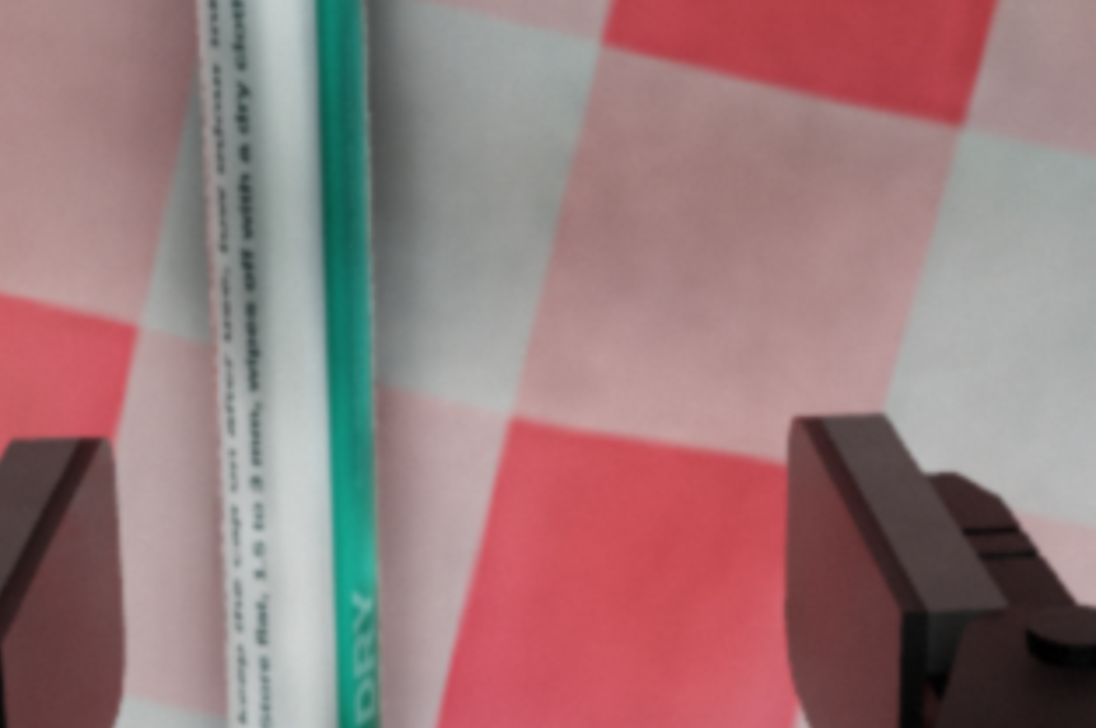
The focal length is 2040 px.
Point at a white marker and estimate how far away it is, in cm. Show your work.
Location: (327, 554)
Opposite edges: (210, 317), (374, 312)
Span in the image = sqrt((374 - 210)^2 + (317 - 312)^2) = 164 px
True span: about 1.6 cm
Distance = focal length * true span / span in the image = 2040 * 1.6 / 164 = 19.9 cm
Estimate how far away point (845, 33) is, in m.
0.216
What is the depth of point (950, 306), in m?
0.223
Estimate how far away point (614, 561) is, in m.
0.223
